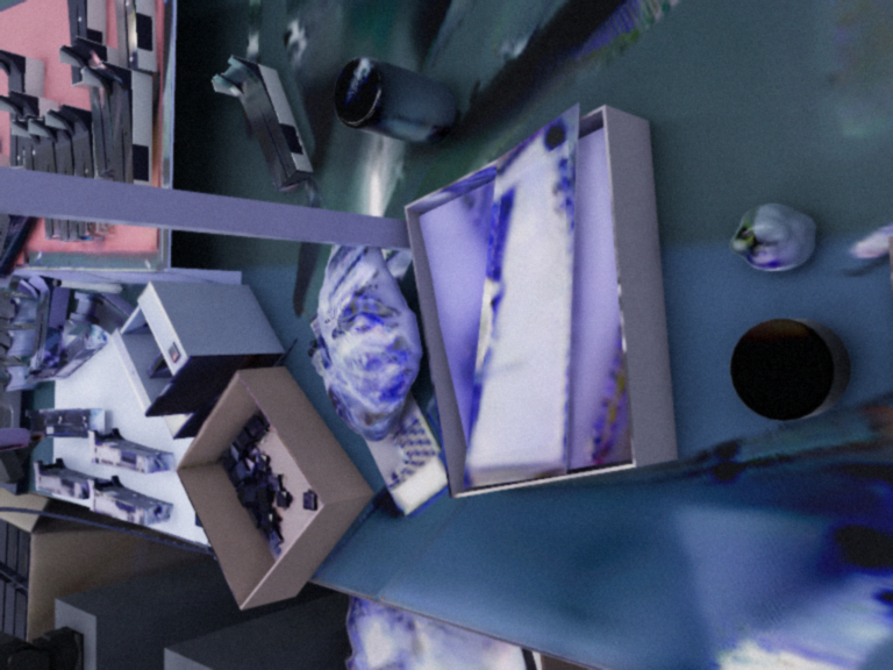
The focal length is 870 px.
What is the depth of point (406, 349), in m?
0.82
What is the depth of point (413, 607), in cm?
95.3
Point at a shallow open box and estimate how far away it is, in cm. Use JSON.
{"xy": [638, 357], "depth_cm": 71.4}
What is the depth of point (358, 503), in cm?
98.2
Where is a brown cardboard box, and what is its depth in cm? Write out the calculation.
Pixel: (248, 555)
Edge pixels: (210, 413), (318, 567)
Span in pixels = √((318 - 210)² + (567 - 413)²) = 188 px
Actual span ≈ 23.2 cm
Depth = focal length × actual span / span in pixels = 870 × 23.2 / 188 = 107.4 cm
